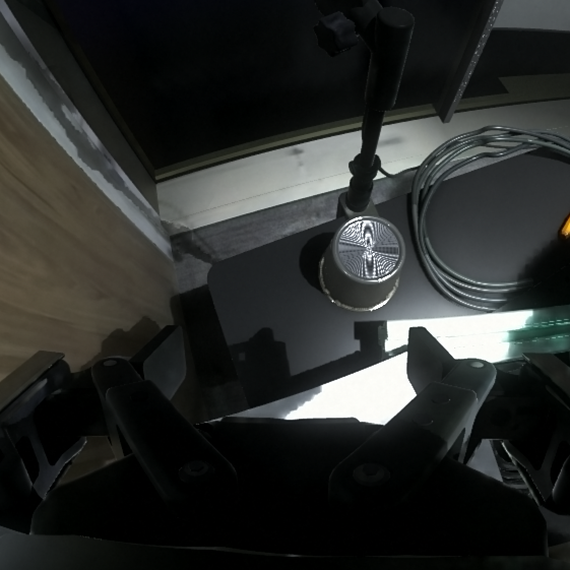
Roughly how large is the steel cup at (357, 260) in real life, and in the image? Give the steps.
True size ≈ 6.3 cm
Opposite edges: (328, 245), (399, 281)
Size in the image = √((399 − 328)² + (281 − 245)²) = 80 px
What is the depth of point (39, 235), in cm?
41.6
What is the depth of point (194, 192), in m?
1.20
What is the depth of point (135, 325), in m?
0.68
